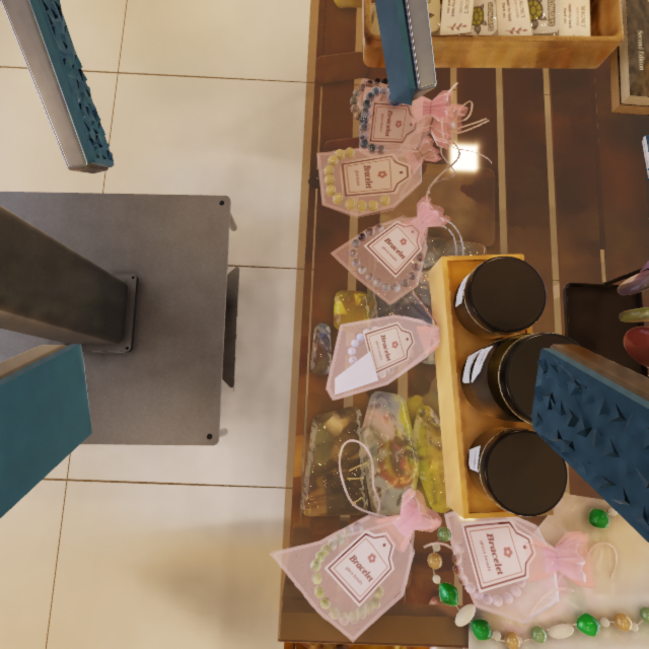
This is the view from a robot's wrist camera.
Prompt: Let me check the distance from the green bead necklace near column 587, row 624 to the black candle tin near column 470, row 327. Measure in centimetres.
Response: 28.8 centimetres

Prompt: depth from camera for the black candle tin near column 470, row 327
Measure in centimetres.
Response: 40.5 centimetres

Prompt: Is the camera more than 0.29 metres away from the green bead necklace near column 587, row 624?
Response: Yep

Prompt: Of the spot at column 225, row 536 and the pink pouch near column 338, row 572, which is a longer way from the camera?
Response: The spot at column 225, row 536

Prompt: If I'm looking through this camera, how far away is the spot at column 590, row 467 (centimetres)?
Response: 7.6 centimetres

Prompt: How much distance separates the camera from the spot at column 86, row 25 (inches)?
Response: 57.7 inches

